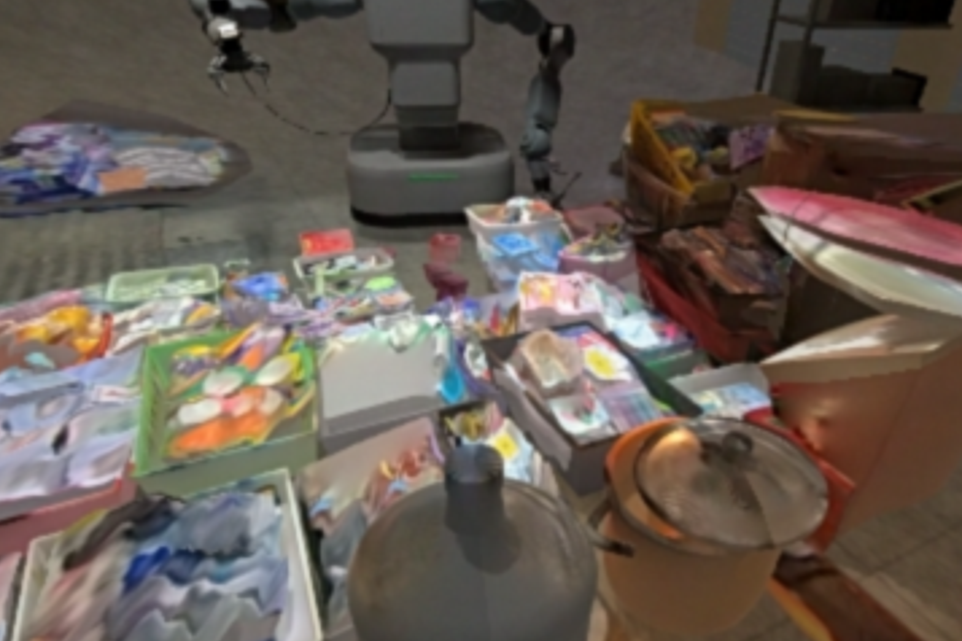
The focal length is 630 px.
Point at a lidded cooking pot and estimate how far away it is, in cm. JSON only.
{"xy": [696, 518], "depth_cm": 83.7}
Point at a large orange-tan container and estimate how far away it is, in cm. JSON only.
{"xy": [879, 416], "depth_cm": 92.3}
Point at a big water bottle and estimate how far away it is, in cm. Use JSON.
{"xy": [437, 628], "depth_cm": 59.9}
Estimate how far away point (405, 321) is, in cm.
152.4
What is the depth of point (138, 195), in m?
2.33
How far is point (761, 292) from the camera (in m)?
1.47
